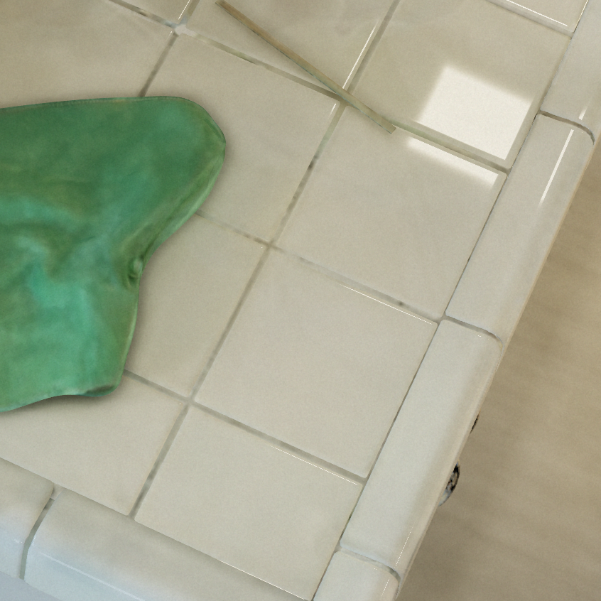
<question>What depth does the camera see the wooden skewer at 369,111 at? Use a full sentence.</question>
<answer>The z-distance from the camera to the wooden skewer at 369,111 is 1.23 metres.</answer>
<question>Distance, the spot at pixel 163,359 to the wooden skewer at 369,111? Use a full sentence.</question>
<answer>Taking depth into account, the spot at pixel 163,359 and the wooden skewer at 369,111 are 0.21 metres apart.</answer>
<question>Say how far the spot at pixel 431,344 is from the spot at pixel 136,69. Use a full sentence.</question>
<answer>The 3D distance between the spot at pixel 431,344 and the spot at pixel 136,69 comes to 0.25 metres.</answer>
<question>What's the distance from my viewpoint to the spot at pixel 431,344? Use a full sentence.</question>
<answer>Measured from the camera, the spot at pixel 431,344 is 1.17 metres away.</answer>
<question>What's the depth to the spot at pixel 381,235? Use a full sentence.</question>
<answer>The estimated depth of the spot at pixel 381,235 from the camera is 1.20 metres.</answer>
